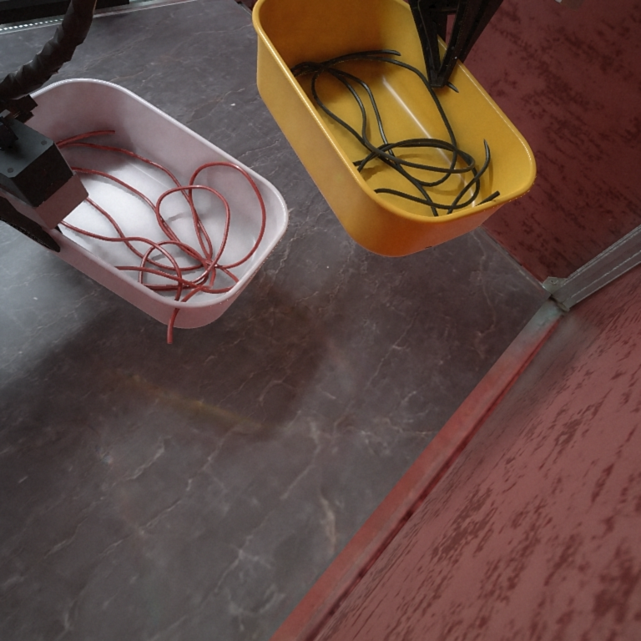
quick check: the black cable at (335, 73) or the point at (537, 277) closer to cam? the black cable at (335, 73)
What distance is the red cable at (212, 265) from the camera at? 401 mm
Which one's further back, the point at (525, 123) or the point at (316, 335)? the point at (525, 123)
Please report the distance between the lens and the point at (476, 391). 507 mm
